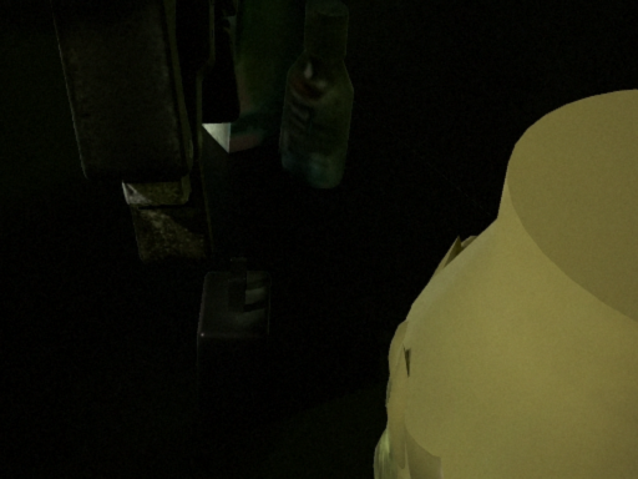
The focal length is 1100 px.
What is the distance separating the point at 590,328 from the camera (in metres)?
0.191

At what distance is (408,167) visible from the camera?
56.9 centimetres

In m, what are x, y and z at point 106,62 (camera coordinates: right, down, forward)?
(-0.051, -0.042, 0.264)

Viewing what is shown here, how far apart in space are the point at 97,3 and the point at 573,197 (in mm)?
120

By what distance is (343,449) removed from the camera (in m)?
0.400

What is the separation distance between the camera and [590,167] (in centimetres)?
22.3

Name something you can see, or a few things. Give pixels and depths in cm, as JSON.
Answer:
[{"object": "small bottle", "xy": [308, 111], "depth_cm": 52.4}, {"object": "black charger", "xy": [239, 348], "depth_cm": 38.5}]

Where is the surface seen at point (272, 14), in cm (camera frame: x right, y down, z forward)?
(-2.2, -10.8, 52.6)

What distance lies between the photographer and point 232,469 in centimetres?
38.8

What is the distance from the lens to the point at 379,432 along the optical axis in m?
0.408

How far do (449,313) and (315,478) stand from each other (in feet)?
0.562

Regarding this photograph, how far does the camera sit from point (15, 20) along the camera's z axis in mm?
684

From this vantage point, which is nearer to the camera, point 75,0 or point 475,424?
point 475,424

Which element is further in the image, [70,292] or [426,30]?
[426,30]

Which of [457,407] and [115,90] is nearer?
[457,407]

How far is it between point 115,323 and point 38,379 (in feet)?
0.142

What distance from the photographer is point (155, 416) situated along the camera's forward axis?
16.04 inches

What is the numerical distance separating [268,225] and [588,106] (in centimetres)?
28.6
